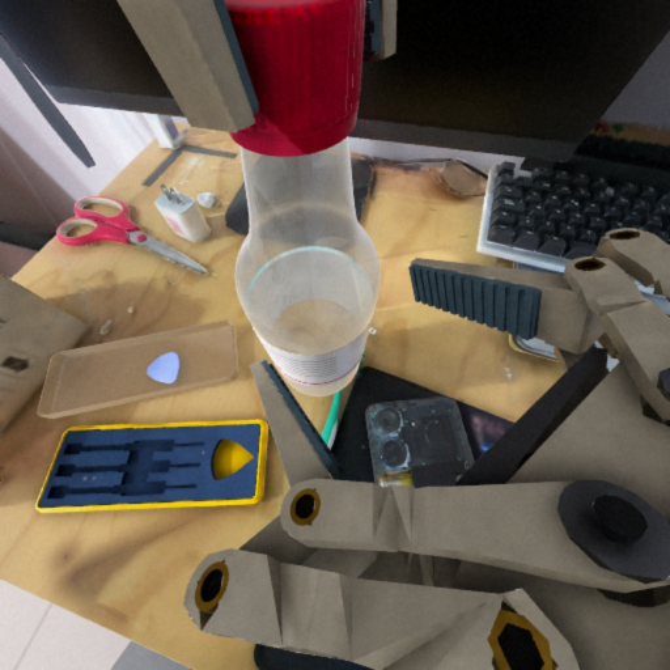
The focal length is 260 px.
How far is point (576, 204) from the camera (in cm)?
28.1
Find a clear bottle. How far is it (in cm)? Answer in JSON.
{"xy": [293, 282], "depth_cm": 8.9}
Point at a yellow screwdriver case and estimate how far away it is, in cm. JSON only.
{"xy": [190, 503], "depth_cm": 19.4}
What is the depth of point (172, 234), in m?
0.330
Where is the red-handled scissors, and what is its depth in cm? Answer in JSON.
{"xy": [149, 244], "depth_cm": 31.3}
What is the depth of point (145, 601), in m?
0.181
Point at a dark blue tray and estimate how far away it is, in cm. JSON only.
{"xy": [141, 465], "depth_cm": 21.0}
